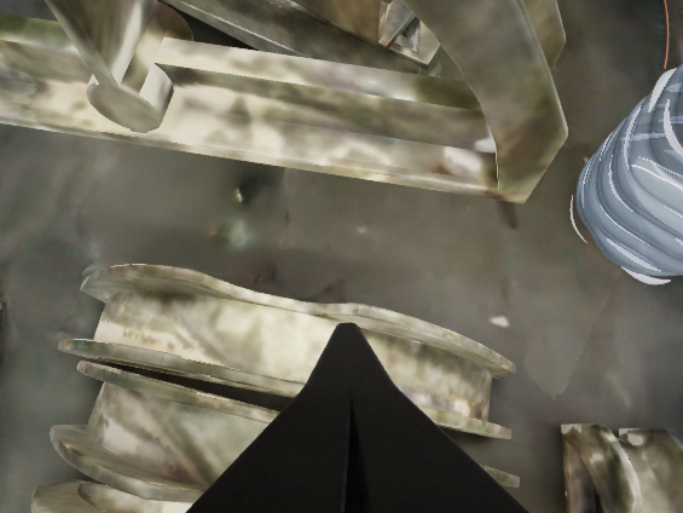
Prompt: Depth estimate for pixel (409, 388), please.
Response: 169 millimetres

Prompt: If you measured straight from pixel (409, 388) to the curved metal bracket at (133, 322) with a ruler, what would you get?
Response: 102 millimetres

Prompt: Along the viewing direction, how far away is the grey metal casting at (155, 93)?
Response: 114 millimetres

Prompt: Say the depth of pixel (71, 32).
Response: 96 millimetres

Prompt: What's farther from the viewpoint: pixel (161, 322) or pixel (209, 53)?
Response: pixel (161, 322)

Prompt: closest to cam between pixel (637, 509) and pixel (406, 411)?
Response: pixel (406, 411)

